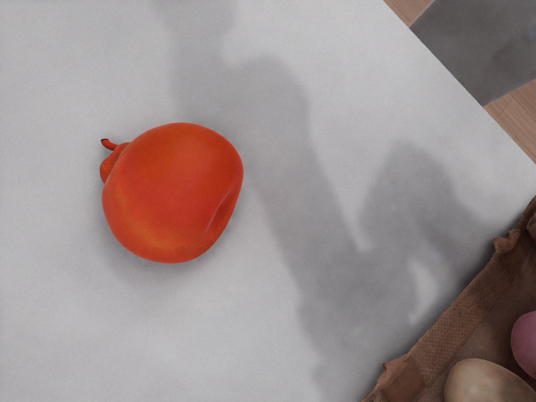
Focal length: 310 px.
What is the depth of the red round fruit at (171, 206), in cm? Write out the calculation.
Actual size ≈ 8.9 cm
Edge pixels: (171, 123), (171, 263)
Apparent size = 263 - 123 = 140 px
Distance from the camera = focal length · actual size / apparent size = 310 · 8.9 / 140 = 19.7 cm
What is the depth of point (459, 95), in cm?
32.3
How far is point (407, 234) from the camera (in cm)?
27.7
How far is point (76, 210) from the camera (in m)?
0.216
